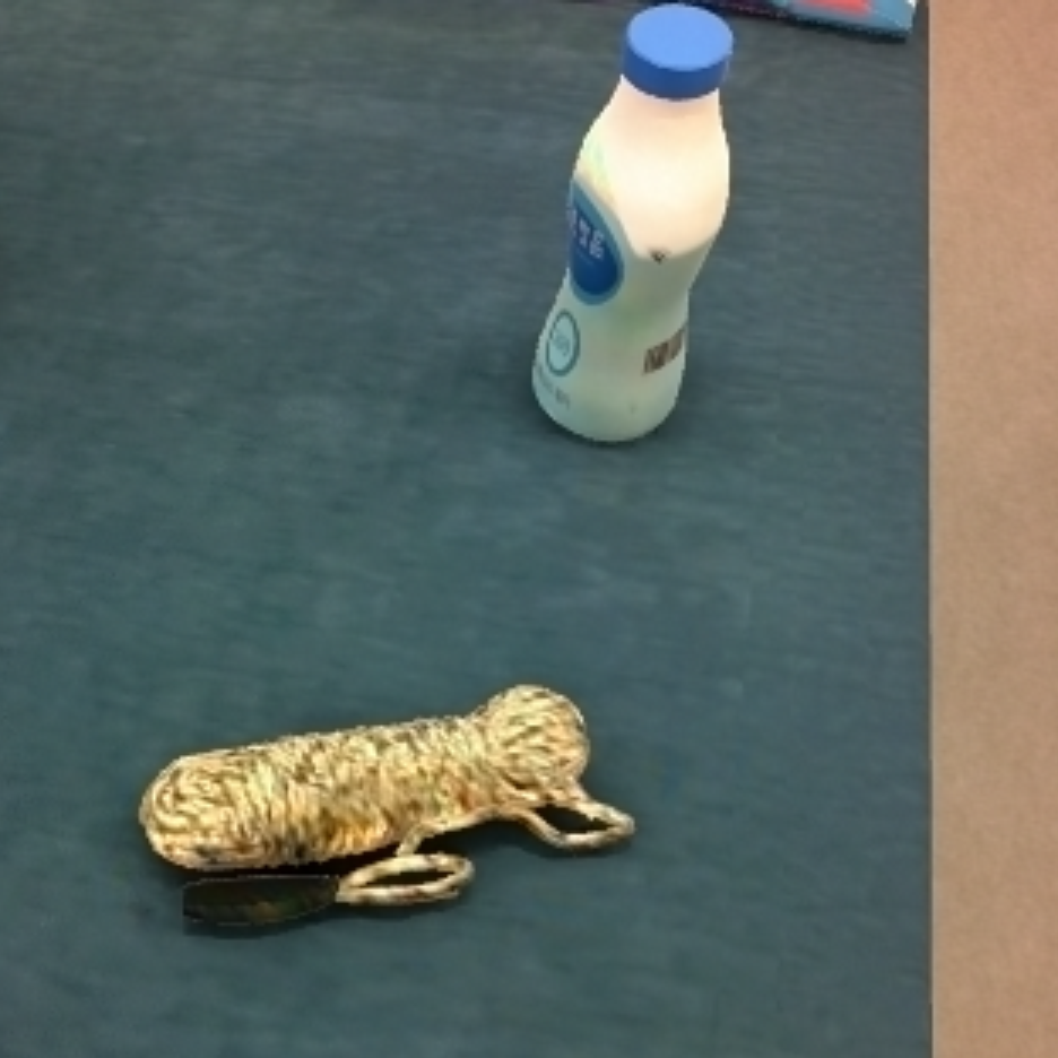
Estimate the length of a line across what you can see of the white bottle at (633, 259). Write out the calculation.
True size: about 5.3 cm
Opposite edges: (570, 247), (698, 272)
Size in the image = sqrt((698 - 570)^2 + (272 - 247)^2) = 130 px
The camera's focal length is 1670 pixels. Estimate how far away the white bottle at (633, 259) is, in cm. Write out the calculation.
Distance from the camera = focal length * true size / size in the image = 1670 * 5.3 / 130 = 68.1 cm
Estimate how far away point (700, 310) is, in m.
0.796
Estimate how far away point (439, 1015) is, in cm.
59.8
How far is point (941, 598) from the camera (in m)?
1.616
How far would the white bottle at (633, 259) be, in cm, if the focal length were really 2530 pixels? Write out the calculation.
Distance from the camera = focal length * true size / size in the image = 2530 * 5.3 / 130 = 103.1 cm
